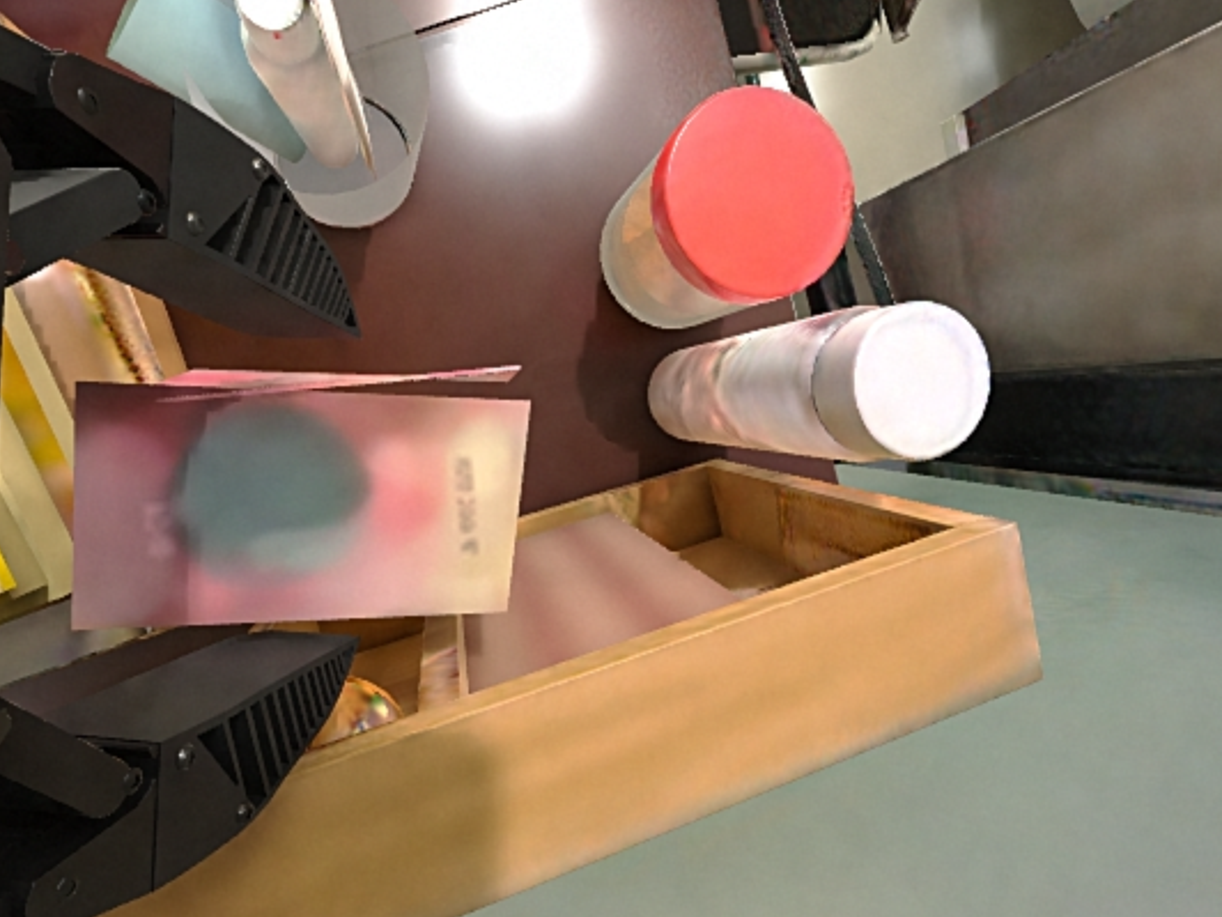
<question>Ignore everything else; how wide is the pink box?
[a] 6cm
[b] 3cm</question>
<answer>[a] 6cm</answer>
